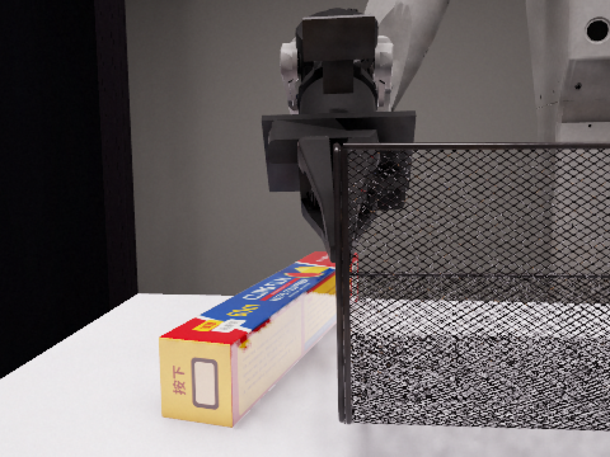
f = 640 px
(1) How far is the spot at pixel (x=590, y=47) to the spot at pixel (x=13, y=386)? Measure in centimetres. Format: JSON
Solution: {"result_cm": 75.1}
(2) Which of these two is further from the camera: the black wire mesh basket at pixel (x=339, y=164), the spot at pixel (x=590, y=47)? Format: JSON
Solution: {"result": "spot at pixel (x=590, y=47)"}
(3) How far does the spot at pixel (x=337, y=290) lie from the point of view of this shot? Measure in centimetres. Format: JSON
Solution: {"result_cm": 33.2}
(4) Looking at this photo, would you say the spot at pixel (x=102, y=320) is nearer to the camera than the spot at pixel (x=13, y=386)? Format: JSON
Solution: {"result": false}
